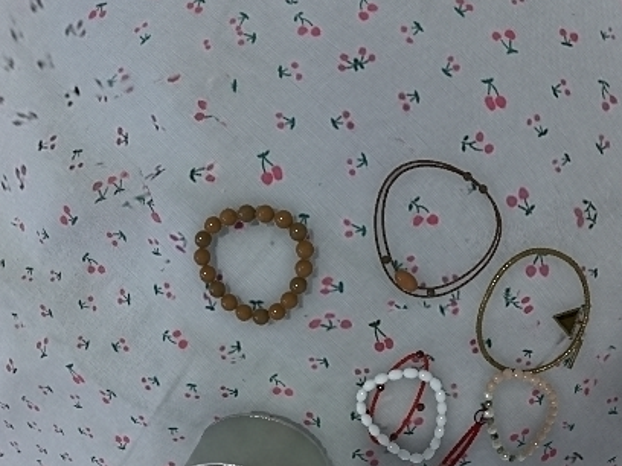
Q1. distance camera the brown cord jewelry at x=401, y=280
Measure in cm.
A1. 22.1 centimetres

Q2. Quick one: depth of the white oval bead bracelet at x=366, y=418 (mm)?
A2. 253 millimetres

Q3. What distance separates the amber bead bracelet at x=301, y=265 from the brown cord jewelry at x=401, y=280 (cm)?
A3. 5.6 centimetres

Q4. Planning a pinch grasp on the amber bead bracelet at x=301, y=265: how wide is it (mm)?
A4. 68 millimetres

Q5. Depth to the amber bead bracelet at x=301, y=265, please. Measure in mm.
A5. 226 millimetres

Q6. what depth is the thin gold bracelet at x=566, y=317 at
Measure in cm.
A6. 20.2 centimetres

